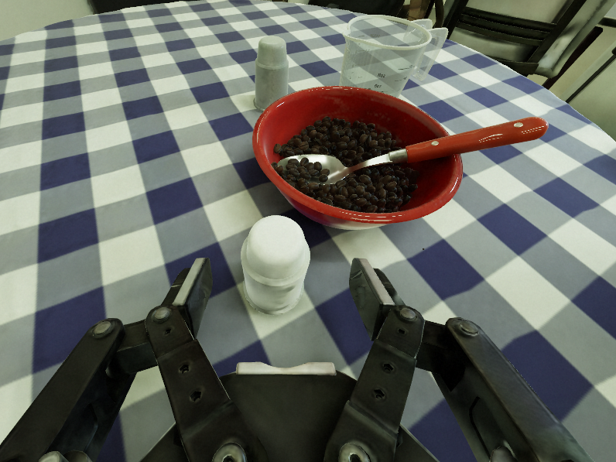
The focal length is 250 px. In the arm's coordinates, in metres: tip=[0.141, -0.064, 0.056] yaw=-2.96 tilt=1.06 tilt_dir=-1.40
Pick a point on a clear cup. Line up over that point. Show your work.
Clear cup: at (385, 42)
Spot straight below the gripper: (278, 284)
Gap right in the image ≈ 0.123 m
Gap up in the image ≈ 0.270 m
Image right, in the arm's axes = (cos(yaw), sin(yaw)) = (cos(-2.96), sin(-2.96)) = (-0.984, -0.181)
Image up, in the arm's axes = (-sin(yaw), cos(yaw)) = (0.181, -0.984)
Move = gap right × image right + gap up × image up = 0.123 × (-0.984, -0.181) + 0.270 × (0.181, -0.984) = (-0.072, -0.288) m
New position = tip + move = (0.141, -0.064) + (-0.072, -0.288) = (0.069, -0.352) m
Length of the move = √((-0.072)² + (-0.288)²) = 0.297 m
Lined up before the move (within 0.02 m)? 0.297 ≥ 0.02, so no
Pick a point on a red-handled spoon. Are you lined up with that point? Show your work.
Red-handled spoon: at (532, 128)
Spot straight below the gripper: (278, 284)
Gap right in the image ≈ 0.170 m
Gap up in the image ≈ 0.082 m
Image right, in the arm's axes = (cos(yaw), sin(yaw)) = (cos(-2.96), sin(-2.96)) = (-0.984, -0.181)
Image up, in the arm's axes = (-sin(yaw), cos(yaw)) = (0.181, -0.984)
Move = gap right × image right + gap up × image up = 0.170 × (-0.984, -0.181) + 0.082 × (0.181, -0.984) = (-0.152, -0.111) m
New position = tip + move = (0.141, -0.064) + (-0.152, -0.111) = (-0.011, -0.175) m
Length of the move = √((-0.152)² + (-0.111)²) = 0.188 m
Lined up (within 0.02 m)? 0.188 ≥ 0.02, so no
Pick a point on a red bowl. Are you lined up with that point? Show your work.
Red bowl: at (375, 106)
Spot straight below the gripper: (278, 284)
Gap right in the image ≈ 0.093 m
Gap up in the image ≈ 0.165 m
Image right, in the arm's axes = (cos(yaw), sin(yaw)) = (cos(-2.96), sin(-2.96)) = (-0.984, -0.181)
Image up, in the arm's axes = (-sin(yaw), cos(yaw)) = (0.181, -0.984)
Move = gap right × image right + gap up × image up = 0.093 × (-0.984, -0.181) + 0.165 × (0.181, -0.984) = (-0.062, -0.179) m
New position = tip + move = (0.141, -0.064) + (-0.062, -0.179) = (0.079, -0.243) m
Length of the move = √((-0.062)² + (-0.179)²) = 0.189 m
Lined up (within 0.02 m)? 0.189 ≥ 0.02, so no
